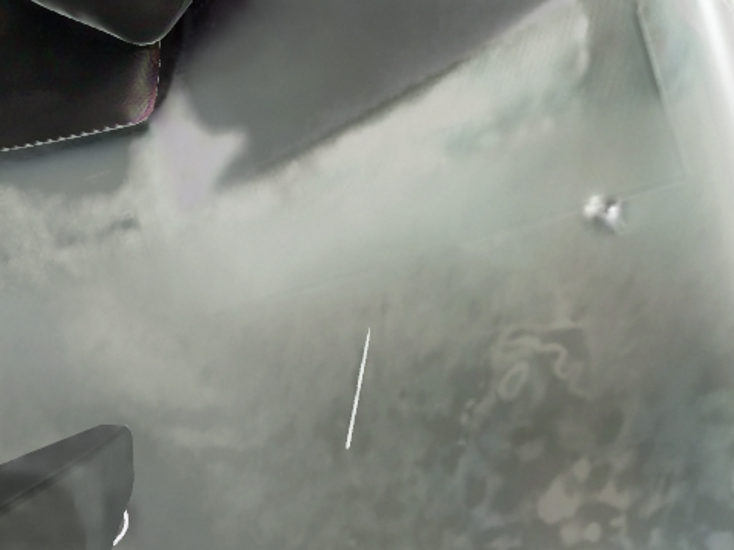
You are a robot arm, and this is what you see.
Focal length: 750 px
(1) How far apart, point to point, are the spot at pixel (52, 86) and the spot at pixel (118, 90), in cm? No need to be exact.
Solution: 2
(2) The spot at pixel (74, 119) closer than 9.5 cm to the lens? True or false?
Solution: False
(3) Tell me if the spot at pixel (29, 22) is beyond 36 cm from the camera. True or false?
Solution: False
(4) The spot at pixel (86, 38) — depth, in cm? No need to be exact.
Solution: 22
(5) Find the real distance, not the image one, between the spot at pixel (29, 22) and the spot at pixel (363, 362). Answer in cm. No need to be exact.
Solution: 14
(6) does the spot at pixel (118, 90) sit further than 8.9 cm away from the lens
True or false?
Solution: True
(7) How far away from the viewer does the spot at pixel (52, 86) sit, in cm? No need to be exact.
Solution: 22
